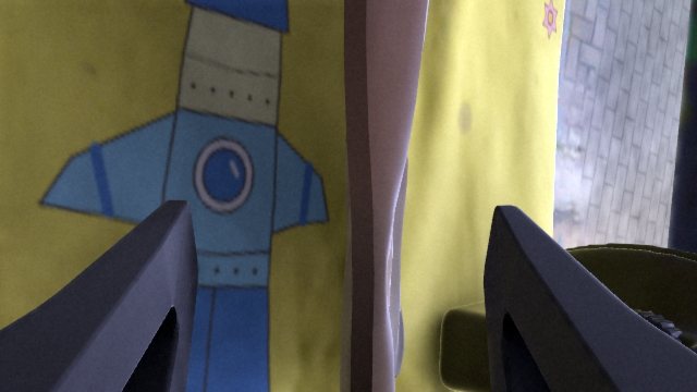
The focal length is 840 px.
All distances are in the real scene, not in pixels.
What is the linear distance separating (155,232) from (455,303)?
36.3 cm

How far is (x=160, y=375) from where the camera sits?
10.3cm

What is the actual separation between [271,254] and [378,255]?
242mm

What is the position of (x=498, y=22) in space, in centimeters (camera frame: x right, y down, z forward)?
(8.3, -9.7, 46.7)

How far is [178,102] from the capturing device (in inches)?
12.56

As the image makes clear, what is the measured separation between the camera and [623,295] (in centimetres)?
42.3

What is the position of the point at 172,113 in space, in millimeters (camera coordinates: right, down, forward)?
(-67, -31, 318)

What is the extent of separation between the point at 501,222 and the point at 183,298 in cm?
4.3

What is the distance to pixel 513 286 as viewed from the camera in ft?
0.326

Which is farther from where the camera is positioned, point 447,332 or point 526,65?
point 526,65

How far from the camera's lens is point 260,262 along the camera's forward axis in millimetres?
351

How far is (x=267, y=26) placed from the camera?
349mm

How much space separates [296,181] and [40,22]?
0.424 feet

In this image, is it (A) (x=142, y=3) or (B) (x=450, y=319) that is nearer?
(A) (x=142, y=3)

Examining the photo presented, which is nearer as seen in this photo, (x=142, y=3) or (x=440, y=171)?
(x=142, y=3)

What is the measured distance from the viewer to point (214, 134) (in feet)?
1.090

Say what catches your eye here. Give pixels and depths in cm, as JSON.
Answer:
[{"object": "brown garment", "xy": [374, 90], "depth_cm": 11.5}]

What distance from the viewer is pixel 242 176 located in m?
0.343
